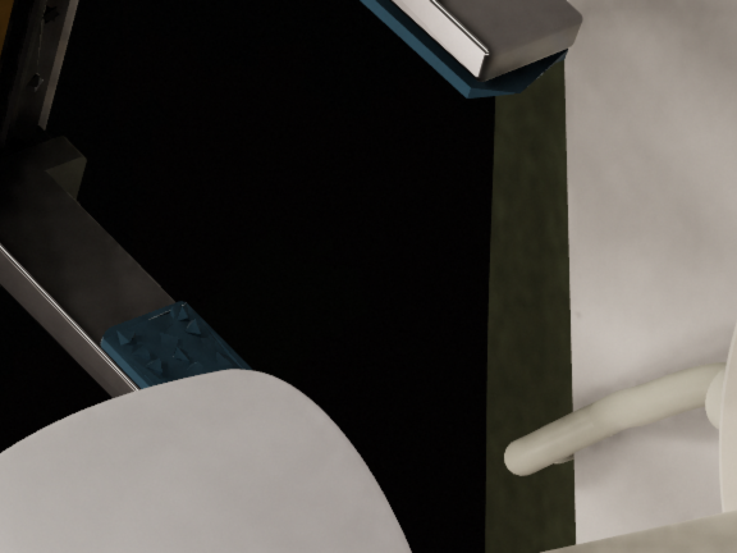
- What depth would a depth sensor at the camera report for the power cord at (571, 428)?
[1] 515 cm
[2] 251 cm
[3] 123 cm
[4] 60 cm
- [4] 60 cm
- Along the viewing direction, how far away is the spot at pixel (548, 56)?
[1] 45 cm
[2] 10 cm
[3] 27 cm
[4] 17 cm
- [1] 45 cm
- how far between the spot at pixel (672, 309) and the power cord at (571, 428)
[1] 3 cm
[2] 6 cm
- [1] 3 cm
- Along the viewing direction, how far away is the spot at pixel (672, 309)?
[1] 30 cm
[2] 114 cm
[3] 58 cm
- [3] 58 cm
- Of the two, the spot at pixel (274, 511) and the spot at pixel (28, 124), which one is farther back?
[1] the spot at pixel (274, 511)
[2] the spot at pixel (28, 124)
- [2] the spot at pixel (28, 124)
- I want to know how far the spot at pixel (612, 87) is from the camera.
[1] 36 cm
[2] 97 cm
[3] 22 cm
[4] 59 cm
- [4] 59 cm
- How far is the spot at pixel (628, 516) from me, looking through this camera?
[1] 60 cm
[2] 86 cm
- [1] 60 cm
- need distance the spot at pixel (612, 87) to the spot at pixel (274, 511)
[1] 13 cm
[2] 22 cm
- [2] 22 cm
